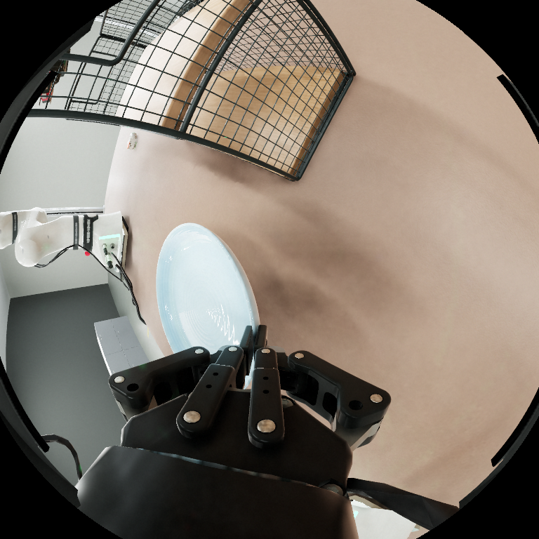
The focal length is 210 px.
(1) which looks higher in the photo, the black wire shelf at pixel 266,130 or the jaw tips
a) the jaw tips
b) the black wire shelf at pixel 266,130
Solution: b) the black wire shelf at pixel 266,130
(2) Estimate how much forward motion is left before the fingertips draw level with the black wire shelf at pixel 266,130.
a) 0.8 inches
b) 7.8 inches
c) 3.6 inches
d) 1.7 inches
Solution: c) 3.6 inches
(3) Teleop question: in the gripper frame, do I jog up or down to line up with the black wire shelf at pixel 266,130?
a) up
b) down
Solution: a) up
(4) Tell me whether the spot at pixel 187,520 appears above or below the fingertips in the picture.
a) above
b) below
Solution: b) below
